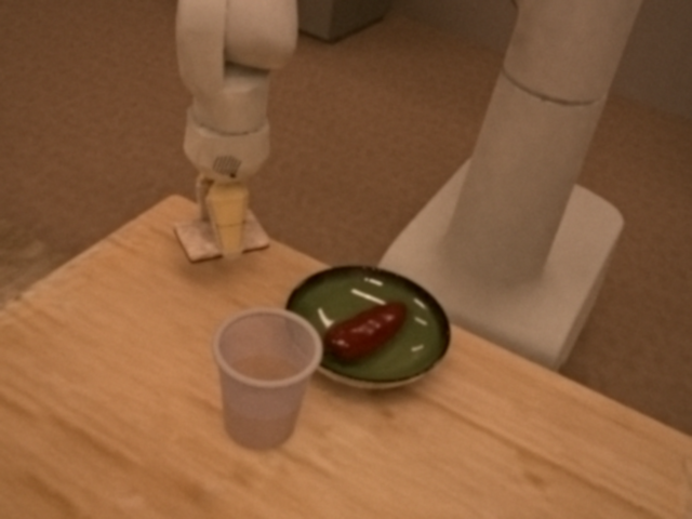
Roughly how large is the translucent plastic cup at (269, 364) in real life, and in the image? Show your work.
Actual size ≈ 14.4 cm
Opposite edges: (260, 307), (282, 444)
Size in pixels = √((282 − 260)² + (444 − 307)²) = 139 px
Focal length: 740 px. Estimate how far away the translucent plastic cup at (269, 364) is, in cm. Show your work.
Distance = focal length × actual size / size in pixels = 740 × 14.4 / 139 = 76.7 cm
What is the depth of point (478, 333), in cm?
126.0
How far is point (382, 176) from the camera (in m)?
2.041
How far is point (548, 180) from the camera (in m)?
1.090
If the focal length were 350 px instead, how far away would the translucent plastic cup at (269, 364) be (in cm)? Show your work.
Distance = focal length × actual size / size in pixels = 350 × 14.4 / 139 = 36.3 cm
